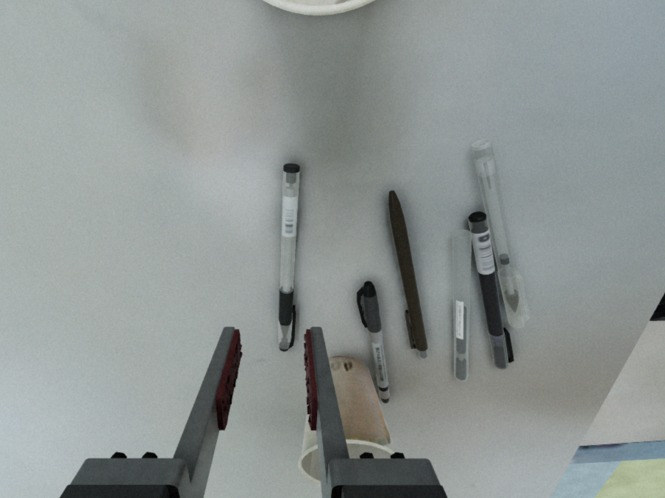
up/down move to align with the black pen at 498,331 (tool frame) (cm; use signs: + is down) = +3.7
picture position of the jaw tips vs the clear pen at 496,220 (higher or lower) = lower
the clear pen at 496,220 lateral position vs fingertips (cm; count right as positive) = +12.6
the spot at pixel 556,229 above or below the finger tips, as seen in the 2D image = above
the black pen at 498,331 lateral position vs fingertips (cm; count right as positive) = +15.7
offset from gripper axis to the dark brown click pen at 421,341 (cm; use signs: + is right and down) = +10.7, +5.1
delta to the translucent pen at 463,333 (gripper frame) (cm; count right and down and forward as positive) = +13.4, +3.9, +5.9
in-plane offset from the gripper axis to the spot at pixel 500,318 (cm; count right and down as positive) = +15.5, +2.5
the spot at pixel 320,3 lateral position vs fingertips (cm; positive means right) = +2.1
